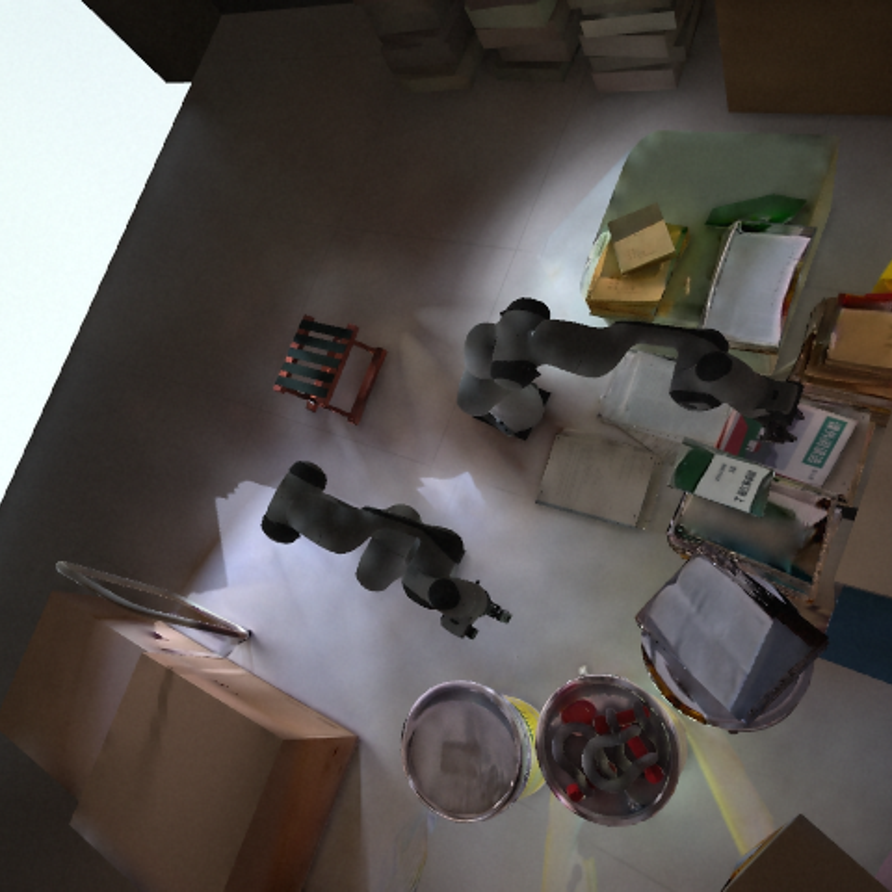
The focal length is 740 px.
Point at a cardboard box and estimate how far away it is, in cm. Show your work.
Pixel: (209, 733)
Opposite edges: (104, 741), (323, 832)
Span in pixels = √((323 - 104)² + (832 - 741)²) = 237 px
Real span ≈ 71.5 cm
Distance = focal length · real span / span in pixels = 740 · 71.5 / 237 = 223.2 cm
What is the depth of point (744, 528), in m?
1.55
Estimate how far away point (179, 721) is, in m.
2.11
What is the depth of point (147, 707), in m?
2.19
